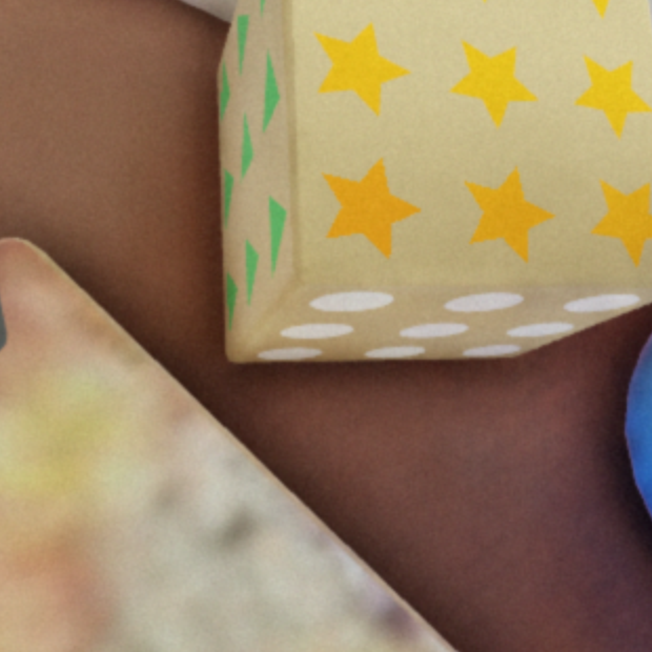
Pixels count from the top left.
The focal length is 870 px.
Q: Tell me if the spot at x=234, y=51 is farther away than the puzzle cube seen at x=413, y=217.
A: Yes.
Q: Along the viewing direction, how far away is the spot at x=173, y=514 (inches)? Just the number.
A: 4.7
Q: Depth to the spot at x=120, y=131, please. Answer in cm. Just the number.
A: 14.9
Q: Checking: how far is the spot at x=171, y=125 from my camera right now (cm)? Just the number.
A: 15.2
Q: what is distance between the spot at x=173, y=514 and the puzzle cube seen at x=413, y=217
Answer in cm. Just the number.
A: 5.2
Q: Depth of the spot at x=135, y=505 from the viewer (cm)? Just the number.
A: 11.9
